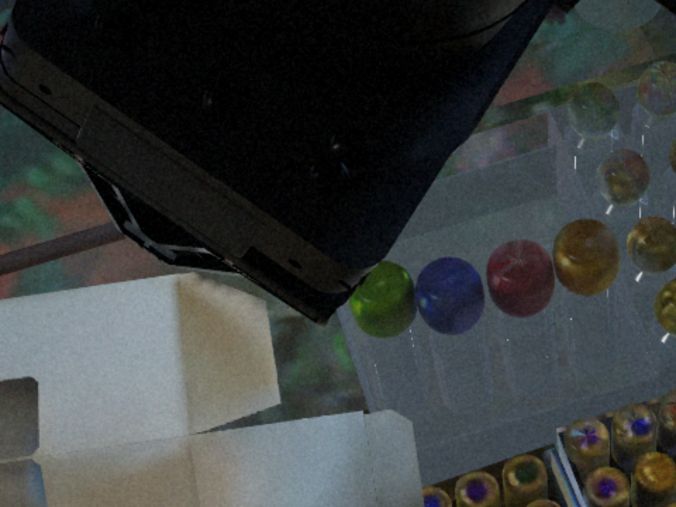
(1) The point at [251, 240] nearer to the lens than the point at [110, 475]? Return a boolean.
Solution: true
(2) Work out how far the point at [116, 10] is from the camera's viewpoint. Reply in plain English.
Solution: 259 millimeters or so.
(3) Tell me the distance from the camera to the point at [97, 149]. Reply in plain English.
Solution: Roughly 270 millimeters.
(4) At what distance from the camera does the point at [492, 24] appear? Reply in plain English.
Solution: 261 millimeters from the camera.
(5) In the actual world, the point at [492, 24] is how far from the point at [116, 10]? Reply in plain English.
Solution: Around 55 millimeters.
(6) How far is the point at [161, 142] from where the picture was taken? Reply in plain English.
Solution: Maybe 257 millimeters.
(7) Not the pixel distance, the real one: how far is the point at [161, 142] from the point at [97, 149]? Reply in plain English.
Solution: The distance is about 17 millimeters.
